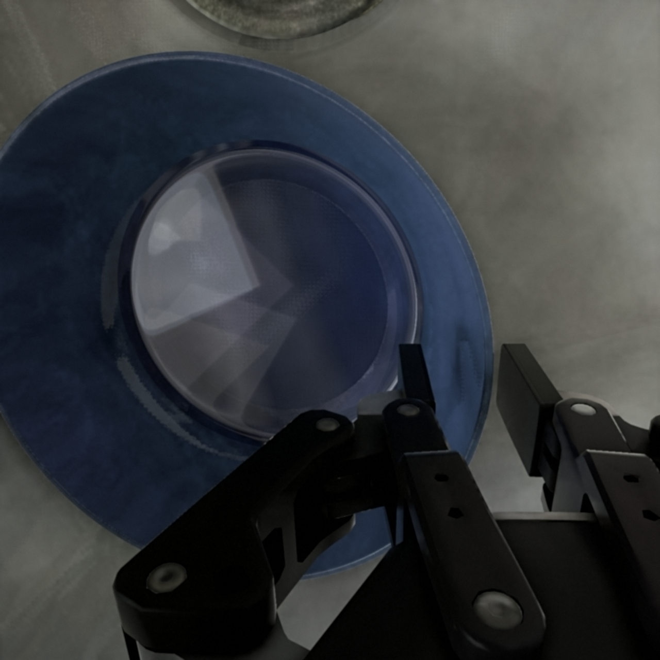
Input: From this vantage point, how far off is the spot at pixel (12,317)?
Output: About 0.197m.
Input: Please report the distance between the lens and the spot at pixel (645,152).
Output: Roughly 0.184m.
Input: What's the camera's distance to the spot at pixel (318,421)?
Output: About 0.121m.
